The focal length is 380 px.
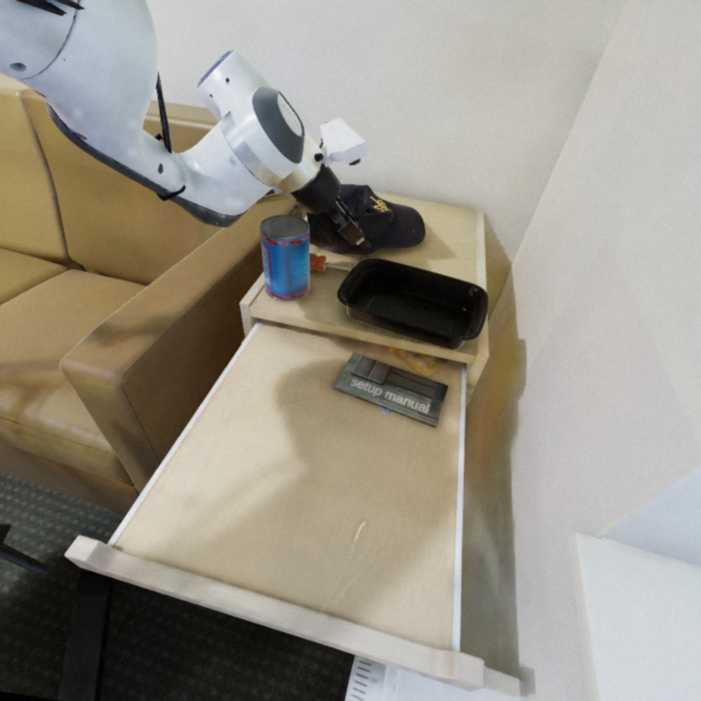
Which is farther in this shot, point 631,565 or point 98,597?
point 98,597

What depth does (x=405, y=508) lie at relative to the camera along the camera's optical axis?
16.81 inches

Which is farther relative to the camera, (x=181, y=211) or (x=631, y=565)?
(x=181, y=211)

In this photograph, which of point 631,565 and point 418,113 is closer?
point 631,565

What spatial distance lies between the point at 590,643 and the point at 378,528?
0.646ft

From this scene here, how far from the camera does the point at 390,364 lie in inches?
23.16

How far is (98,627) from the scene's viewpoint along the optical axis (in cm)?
81.8

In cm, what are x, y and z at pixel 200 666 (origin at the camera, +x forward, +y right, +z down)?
(84.5, -33.4, 70.3)

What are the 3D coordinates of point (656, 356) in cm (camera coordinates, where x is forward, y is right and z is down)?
(32.5, 26.2, 0.5)

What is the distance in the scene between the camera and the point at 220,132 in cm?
45.2

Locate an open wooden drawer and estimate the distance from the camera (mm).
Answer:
(350, 499), 429 mm

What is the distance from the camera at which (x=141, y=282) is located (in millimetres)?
1116

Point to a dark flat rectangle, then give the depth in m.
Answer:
(425, 394), 0.544 m

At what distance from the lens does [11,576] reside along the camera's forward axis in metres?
0.94

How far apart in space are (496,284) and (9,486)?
1.50 meters

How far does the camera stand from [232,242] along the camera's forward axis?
816 mm

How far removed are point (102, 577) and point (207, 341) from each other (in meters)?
0.65

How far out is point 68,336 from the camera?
89.7 cm

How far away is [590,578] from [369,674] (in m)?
0.25

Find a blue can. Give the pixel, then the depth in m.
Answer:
(292, 232), 0.560 m

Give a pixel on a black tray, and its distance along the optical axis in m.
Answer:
(390,308), 0.622 m
